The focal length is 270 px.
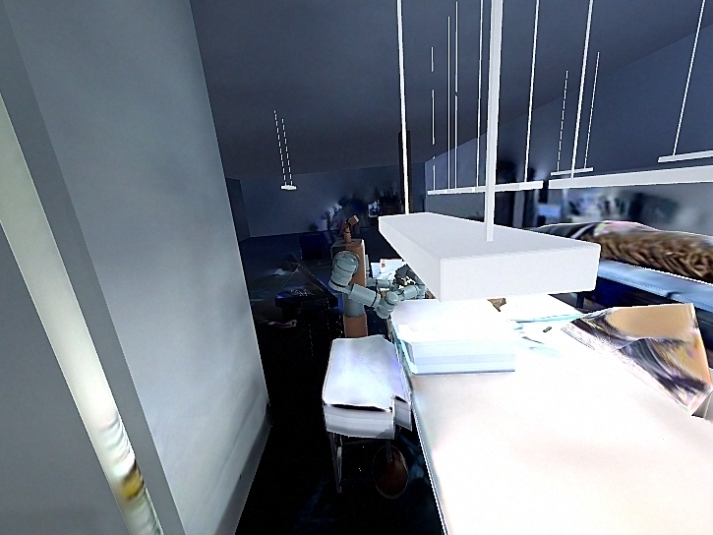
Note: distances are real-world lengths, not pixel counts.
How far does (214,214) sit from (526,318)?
1985mm

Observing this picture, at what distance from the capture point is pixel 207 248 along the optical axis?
135.6 centimetres

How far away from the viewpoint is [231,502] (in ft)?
4.485

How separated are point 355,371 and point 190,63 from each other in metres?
1.771

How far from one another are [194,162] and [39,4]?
647mm

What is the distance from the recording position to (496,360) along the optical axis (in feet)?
4.123

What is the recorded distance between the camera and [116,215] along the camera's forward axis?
843mm

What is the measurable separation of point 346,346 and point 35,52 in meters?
1.591

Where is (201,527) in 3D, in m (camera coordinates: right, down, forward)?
(-0.648, 1.090, 1.115)

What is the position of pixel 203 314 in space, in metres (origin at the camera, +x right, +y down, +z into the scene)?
(-0.724, 0.222, 1.263)

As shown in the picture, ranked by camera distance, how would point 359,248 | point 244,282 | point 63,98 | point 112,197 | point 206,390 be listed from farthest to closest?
point 244,282, point 359,248, point 206,390, point 112,197, point 63,98

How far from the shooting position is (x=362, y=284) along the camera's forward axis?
5.469 feet

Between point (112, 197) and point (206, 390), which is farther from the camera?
point (206, 390)

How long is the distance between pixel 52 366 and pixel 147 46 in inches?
47.50

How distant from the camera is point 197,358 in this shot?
1.189 m

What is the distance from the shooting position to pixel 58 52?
2.328 ft

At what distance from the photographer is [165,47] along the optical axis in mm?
1161

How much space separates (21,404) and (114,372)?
0.353m

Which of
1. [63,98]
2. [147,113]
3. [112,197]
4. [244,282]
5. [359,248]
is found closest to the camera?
[63,98]

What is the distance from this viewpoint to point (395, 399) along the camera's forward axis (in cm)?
120.3

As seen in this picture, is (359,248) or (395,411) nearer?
(395,411)

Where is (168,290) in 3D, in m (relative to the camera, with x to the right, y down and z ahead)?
(-0.737, 0.092, 1.047)

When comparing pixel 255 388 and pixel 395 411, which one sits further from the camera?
pixel 255 388
